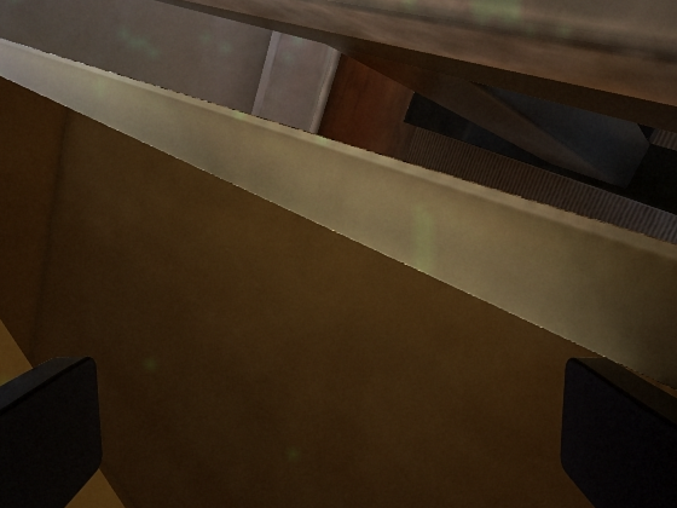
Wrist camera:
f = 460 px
Question: What depth does the camera see the spot at pixel (27, 339) at in centimetres? Return JSON.
Answer: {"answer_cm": 67.3}

Question: What depth does the camera see the spot at pixel (290, 471) at in centimetres? Return JSON.
Answer: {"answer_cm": 34.7}

Question: What depth does the camera see the spot at pixel (501, 1) at in centimetres? Return JSON.
Answer: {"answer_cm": 6.6}

Question: What depth does the camera see the spot at pixel (336, 108) at in centimetres? Return JSON.
Answer: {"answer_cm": 102.1}

